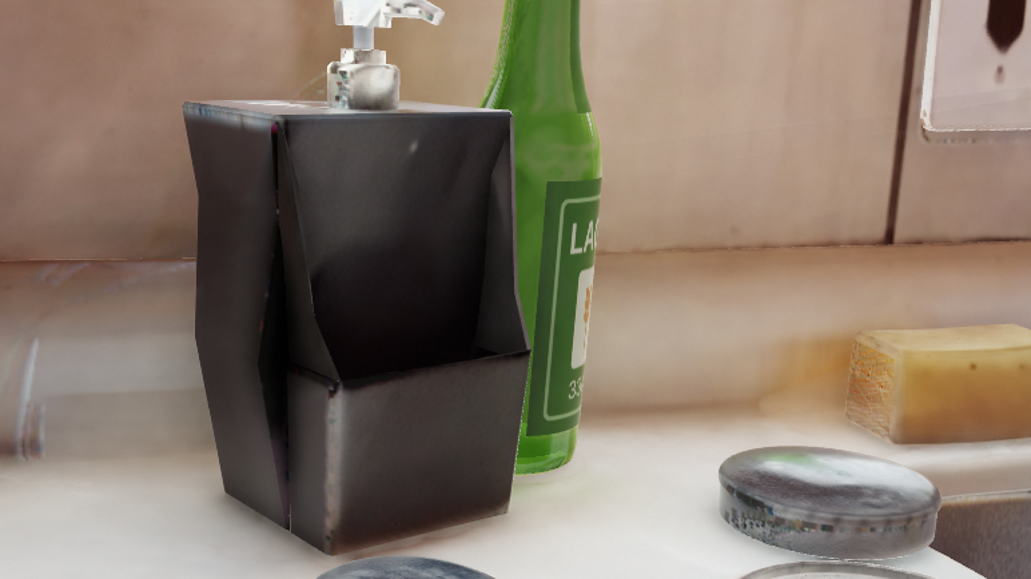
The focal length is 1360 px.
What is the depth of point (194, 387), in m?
0.589
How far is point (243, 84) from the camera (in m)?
0.592
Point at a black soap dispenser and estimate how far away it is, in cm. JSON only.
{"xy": [325, 360], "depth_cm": 45.8}
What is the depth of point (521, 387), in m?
0.508
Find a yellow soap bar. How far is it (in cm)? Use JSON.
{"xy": [986, 406], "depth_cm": 62.4}
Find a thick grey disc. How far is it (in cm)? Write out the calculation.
Position in the image: (789, 506)
Edge pixels: (719, 489), (937, 516)
Size in pixels = √((937 - 719)² + (516 - 489)²) = 220 px
True size ≈ 7.8 cm
Distance = focal length × true size / size in pixels = 1360 × 7.8 / 220 = 48.2 cm
